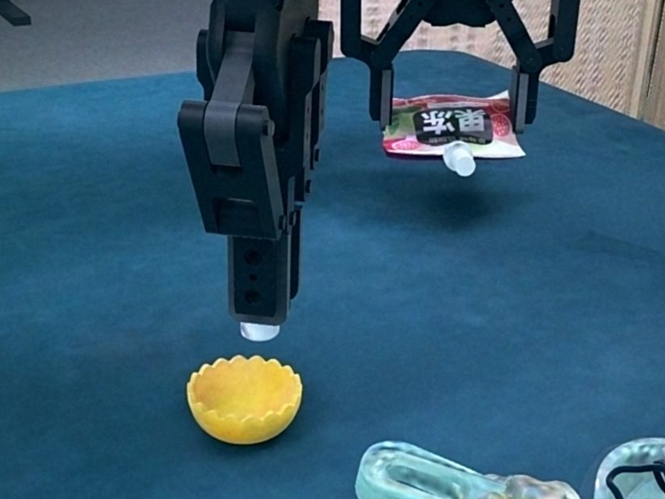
d(the yellow scalloped cup located at (248, 408), the drink pouch located at (477, 126)) ... 9.9 inches.
excess range of the drink pouch located at (477, 126) relative to the surface at (242, 33) ... 11.7 inches.
the yellow scalloped cup located at (248, 408) distance to camera ... 17.2 inches.
lens-to-surface at (77, 287) distance ... 21.1 inches.
